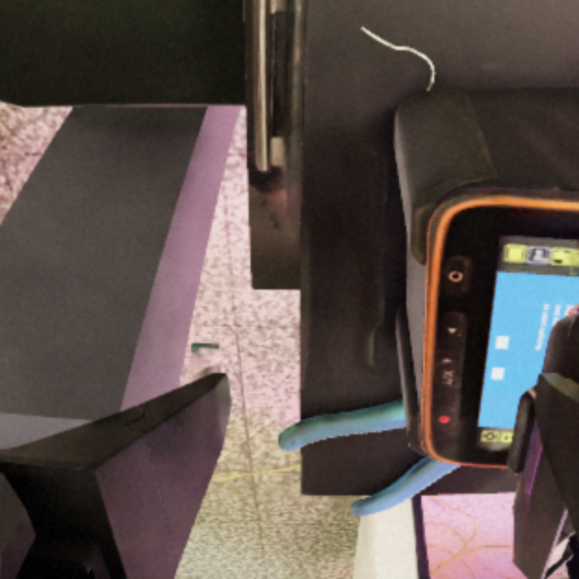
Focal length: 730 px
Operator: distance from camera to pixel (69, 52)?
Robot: approximately 60.6cm
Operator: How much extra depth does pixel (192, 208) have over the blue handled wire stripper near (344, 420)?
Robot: approximately 27.2cm
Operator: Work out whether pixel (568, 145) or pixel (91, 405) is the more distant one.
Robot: pixel (91, 405)
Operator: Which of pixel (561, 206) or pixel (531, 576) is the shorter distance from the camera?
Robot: pixel (561, 206)
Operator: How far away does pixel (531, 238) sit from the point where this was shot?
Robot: approximately 21.8cm
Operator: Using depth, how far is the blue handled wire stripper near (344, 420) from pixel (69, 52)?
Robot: approximately 41.9cm
